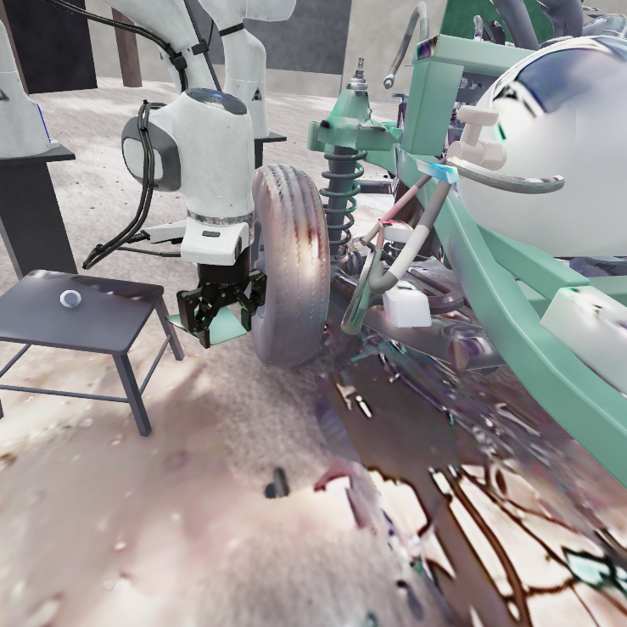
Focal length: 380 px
depth reading for the tube at [425, 226] (inches): 18.6
Euclidean the hose at [424, 34]–the spot at pixel [121, 171] (inches): 67.9
estimated depth of the stool at [103, 312] (inches): 26.1
camera depth of the hose at [424, 34] (inches): 24.1
the stool at [103, 312] ↔ the tube at [425, 226] distance (inches): 21.4
